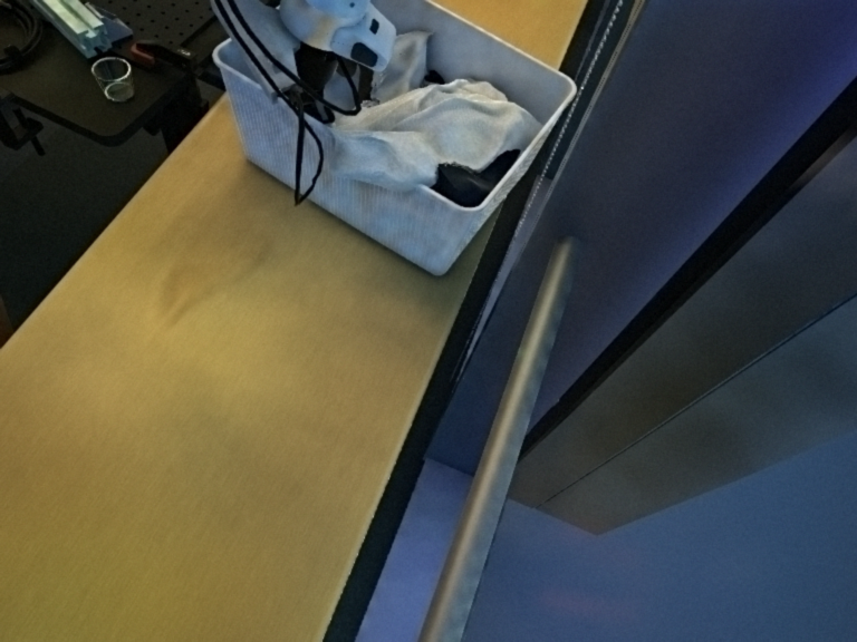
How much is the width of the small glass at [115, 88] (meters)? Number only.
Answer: 0.044
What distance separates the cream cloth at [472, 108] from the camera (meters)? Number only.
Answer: 0.697
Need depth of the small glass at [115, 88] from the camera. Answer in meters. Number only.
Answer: 0.802
